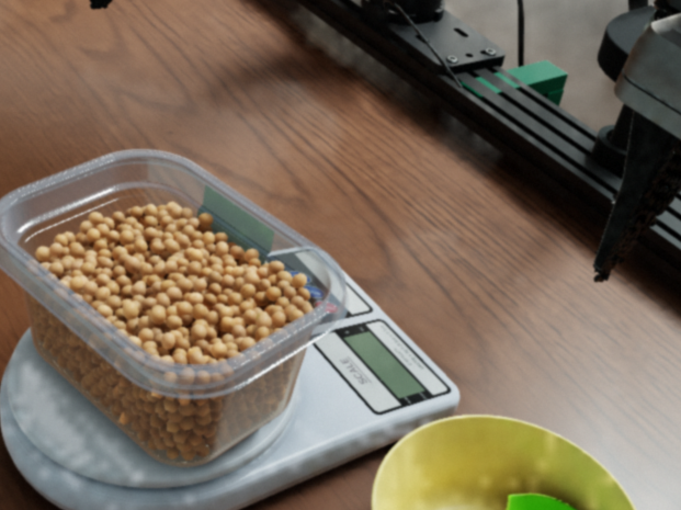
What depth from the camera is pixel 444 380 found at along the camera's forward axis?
0.55 metres

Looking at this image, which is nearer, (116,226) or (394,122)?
(116,226)

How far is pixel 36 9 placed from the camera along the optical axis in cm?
86.6

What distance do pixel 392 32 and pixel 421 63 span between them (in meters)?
0.04

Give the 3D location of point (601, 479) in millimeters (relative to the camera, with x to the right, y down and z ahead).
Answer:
(120, 103, 473)

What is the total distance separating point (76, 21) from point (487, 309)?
449 millimetres

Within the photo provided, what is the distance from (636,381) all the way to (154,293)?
0.967 ft

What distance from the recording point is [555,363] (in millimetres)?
600

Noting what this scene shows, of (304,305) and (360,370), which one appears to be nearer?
(304,305)

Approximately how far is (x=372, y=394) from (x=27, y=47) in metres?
0.45

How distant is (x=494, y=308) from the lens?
63.2 cm

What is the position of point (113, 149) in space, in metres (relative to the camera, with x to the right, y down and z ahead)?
(-0.158, -0.073, 0.713)

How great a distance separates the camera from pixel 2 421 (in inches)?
18.82

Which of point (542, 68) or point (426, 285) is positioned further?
point (542, 68)

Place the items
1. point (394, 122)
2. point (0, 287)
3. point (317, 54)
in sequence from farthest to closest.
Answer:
1. point (317, 54)
2. point (394, 122)
3. point (0, 287)

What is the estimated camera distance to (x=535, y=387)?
0.58 metres

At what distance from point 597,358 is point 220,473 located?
25.7cm

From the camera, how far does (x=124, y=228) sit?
1.633ft

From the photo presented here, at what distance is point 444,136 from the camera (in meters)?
0.79

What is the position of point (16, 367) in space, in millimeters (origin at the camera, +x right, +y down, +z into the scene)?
(-154, 54, 488)

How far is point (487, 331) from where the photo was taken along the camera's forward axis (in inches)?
24.18

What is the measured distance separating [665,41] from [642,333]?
402 mm

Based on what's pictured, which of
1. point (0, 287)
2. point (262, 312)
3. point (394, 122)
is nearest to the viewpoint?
point (262, 312)
